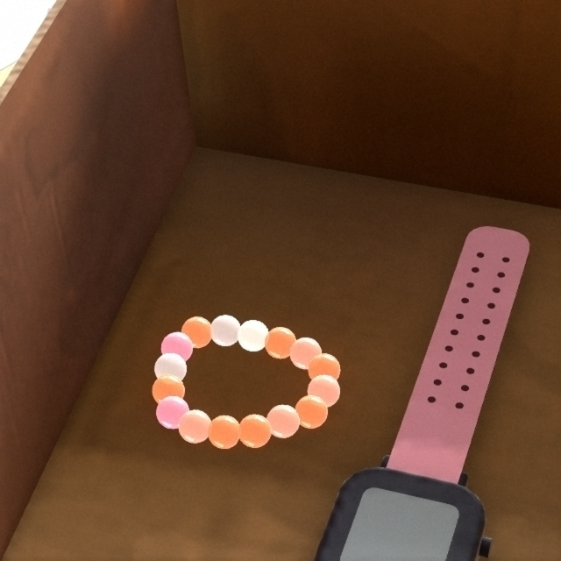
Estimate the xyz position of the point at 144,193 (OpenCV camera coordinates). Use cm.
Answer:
(-4.3, -2.7, 51.8)

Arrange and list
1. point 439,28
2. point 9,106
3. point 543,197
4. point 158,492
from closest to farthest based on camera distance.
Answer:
point 9,106 → point 158,492 → point 439,28 → point 543,197

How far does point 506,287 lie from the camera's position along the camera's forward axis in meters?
0.50

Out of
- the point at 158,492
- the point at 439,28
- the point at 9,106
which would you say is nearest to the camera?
the point at 9,106

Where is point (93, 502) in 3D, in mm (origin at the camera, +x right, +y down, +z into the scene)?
(-52, 61, 454)

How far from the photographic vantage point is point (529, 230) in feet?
1.75

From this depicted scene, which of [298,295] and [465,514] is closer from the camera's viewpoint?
[465,514]

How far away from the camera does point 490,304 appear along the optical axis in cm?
49.1

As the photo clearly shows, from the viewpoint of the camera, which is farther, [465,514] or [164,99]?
[164,99]

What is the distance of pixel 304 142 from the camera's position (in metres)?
0.55

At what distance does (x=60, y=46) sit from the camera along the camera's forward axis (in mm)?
433

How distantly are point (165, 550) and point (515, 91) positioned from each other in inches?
7.20

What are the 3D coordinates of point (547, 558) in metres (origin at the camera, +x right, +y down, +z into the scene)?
(0.071, 0.074, 0.436)

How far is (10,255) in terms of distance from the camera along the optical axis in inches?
16.51

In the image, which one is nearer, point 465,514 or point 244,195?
point 465,514

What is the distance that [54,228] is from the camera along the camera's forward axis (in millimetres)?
447

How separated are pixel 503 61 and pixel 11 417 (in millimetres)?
189

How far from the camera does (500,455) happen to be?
1.519 ft

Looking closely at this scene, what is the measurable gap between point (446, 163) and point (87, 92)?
138mm

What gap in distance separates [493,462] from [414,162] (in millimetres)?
124

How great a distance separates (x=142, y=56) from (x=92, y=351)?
0.09 meters

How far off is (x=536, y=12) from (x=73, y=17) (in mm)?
143

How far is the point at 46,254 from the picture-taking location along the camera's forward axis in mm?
444
